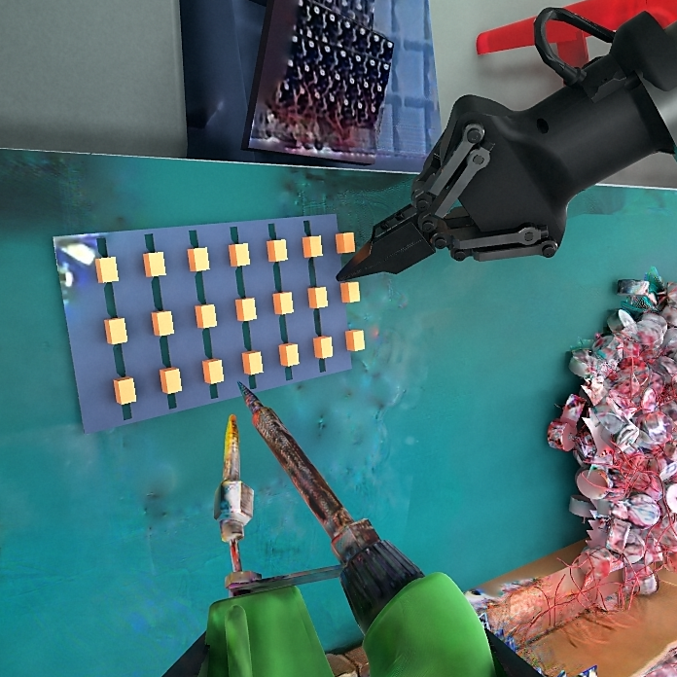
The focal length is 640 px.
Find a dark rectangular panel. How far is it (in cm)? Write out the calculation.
Pixel: (302, 81)
Endpoints: (307, 158), (332, 9)
Apparent size = √((332 − 307)² + (158 − 9)²) = 151 px
Real size ≈ 20.0 cm
Distance from the camera = focal length × real size / apparent size = 640 × 20.0 / 151 = 84.8 cm
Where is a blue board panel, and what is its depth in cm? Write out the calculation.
Pixel: (267, 360)
Endpoints: (69, 335), (358, 289)
Apparent size = √((358 − 69)² + (335 − 289)²) = 293 px
Real size ≈ 16.7 cm
Distance from the camera = focal length × real size / apparent size = 640 × 16.7 / 293 = 36.5 cm
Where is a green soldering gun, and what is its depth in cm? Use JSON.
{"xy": [410, 661], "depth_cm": 13.7}
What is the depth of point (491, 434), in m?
0.483
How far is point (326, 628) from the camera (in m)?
0.406
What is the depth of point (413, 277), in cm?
43.1
